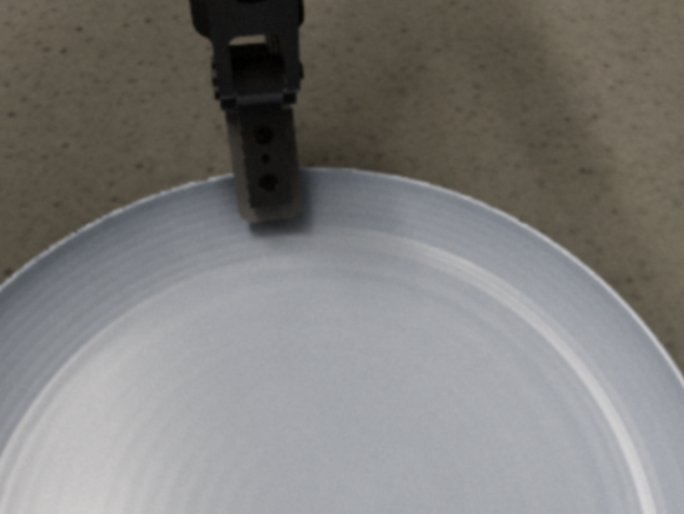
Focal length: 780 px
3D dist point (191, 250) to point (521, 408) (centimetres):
12.4
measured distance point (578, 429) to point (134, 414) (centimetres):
13.9
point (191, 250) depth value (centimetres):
27.6
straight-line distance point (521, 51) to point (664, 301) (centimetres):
15.3
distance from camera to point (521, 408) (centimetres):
24.8
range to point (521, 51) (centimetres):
38.6
